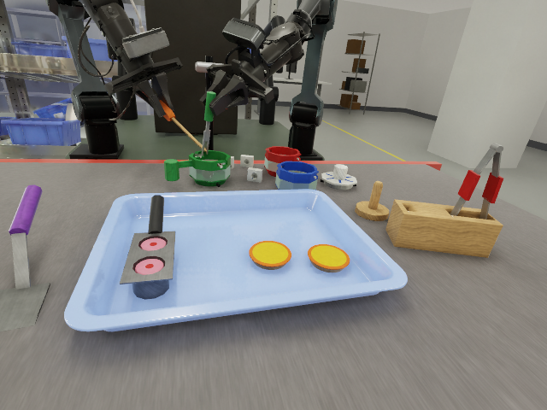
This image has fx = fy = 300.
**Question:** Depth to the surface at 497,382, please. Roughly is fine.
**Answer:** 26 cm

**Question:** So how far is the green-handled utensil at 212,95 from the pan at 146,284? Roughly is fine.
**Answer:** 37 cm

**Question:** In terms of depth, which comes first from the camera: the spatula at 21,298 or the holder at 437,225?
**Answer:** the spatula

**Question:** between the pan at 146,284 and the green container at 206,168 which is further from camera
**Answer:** the green container

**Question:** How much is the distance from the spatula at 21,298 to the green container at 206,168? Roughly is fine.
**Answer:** 34 cm

